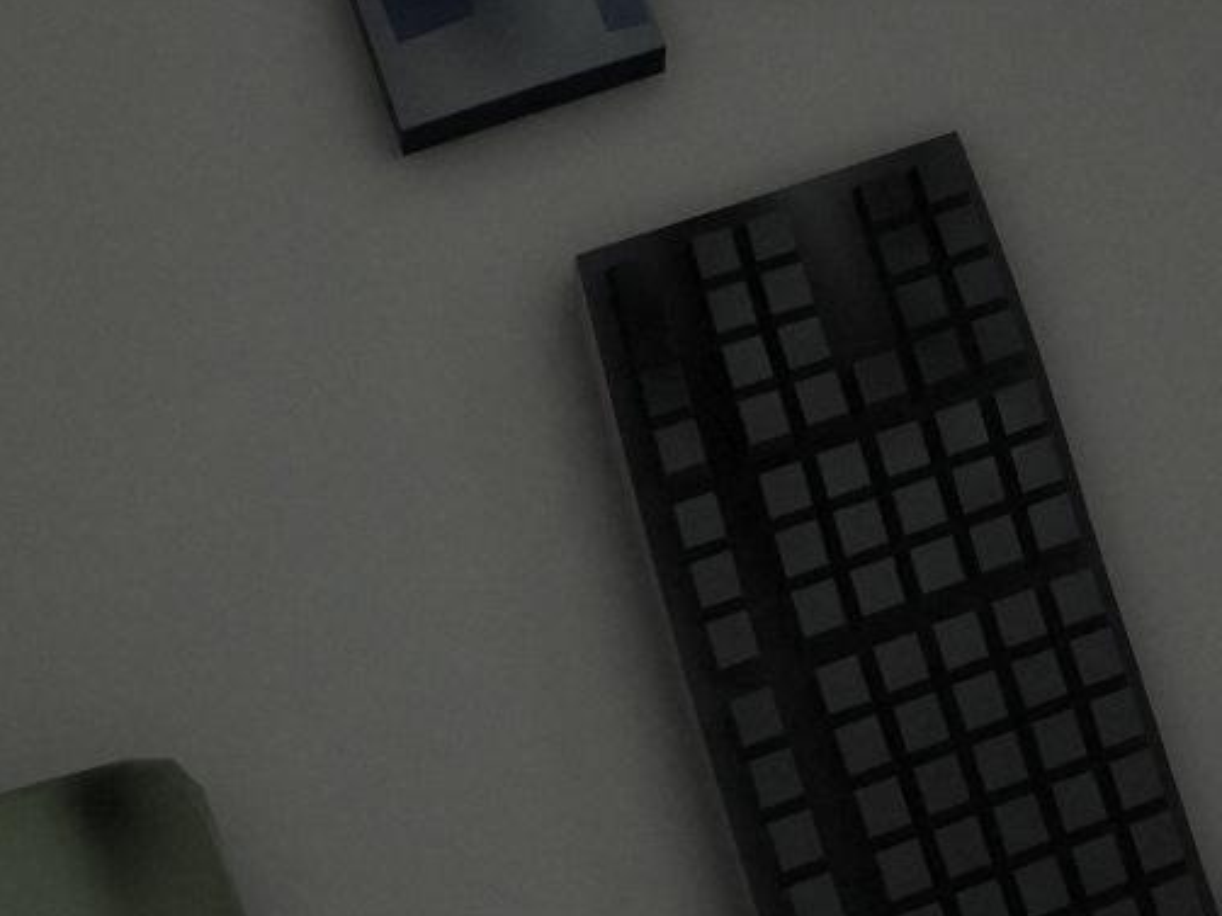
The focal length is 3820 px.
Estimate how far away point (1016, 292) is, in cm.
103.3
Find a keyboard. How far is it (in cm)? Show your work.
Position in the image: (822, 326)
Edges: (680, 695), (1102, 560)
Size in the image = sqrt((1102 - 680)^2 + (695 - 560)^2) = 443 px
True size: about 11.9 cm
Distance = focal length * true size / size in the image = 3820 * 11.9 / 443 = 102.6 cm
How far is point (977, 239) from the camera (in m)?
1.03
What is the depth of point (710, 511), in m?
0.98
